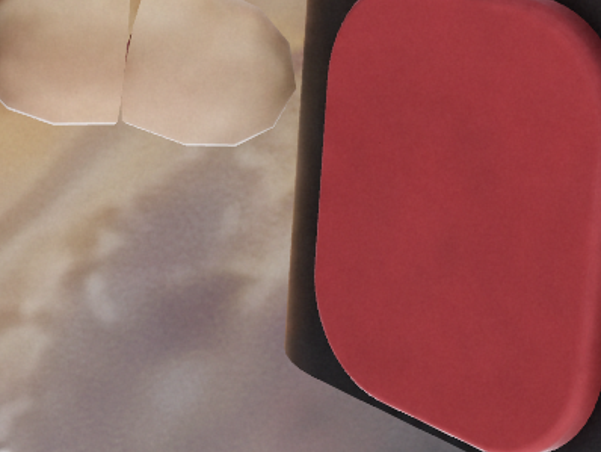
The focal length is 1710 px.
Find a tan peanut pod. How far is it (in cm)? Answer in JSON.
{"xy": [216, 86], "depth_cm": 14.8}
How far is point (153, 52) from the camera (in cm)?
14.9
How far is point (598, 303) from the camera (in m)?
0.119
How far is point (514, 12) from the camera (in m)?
0.123
